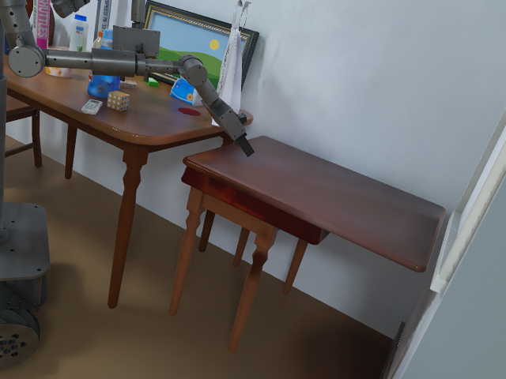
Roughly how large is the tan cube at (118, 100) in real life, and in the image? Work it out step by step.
Physical size ~ 7.3 cm
Opposite edges: (107, 99), (128, 102)
Apparent size = sqrt((128 - 107)**2 + (102 - 99)**2) = 21 px
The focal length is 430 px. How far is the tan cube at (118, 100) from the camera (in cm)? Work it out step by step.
Depth = focal length * physical size / apparent size = 430 * 7.3 / 21 = 149.5 cm
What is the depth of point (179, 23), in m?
2.090
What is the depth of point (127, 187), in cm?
150.6
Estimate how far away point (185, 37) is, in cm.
208.4
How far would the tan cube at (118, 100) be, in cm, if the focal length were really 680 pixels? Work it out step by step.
Depth = focal length * physical size / apparent size = 680 * 7.3 / 21 = 236.4 cm
